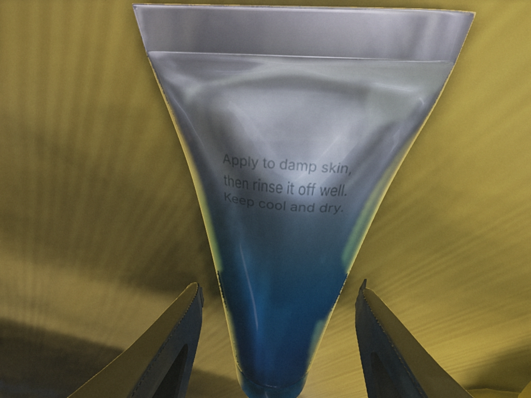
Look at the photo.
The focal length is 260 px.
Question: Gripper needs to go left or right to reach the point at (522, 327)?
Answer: right

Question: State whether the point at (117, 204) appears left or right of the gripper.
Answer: left

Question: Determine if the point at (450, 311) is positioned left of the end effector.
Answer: no

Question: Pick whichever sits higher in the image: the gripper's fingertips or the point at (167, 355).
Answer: the gripper's fingertips

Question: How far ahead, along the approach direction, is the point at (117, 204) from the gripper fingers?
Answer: 0.5 centimetres

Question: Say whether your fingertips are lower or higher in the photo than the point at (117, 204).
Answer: lower

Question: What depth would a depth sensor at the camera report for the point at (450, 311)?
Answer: 11.5 centimetres

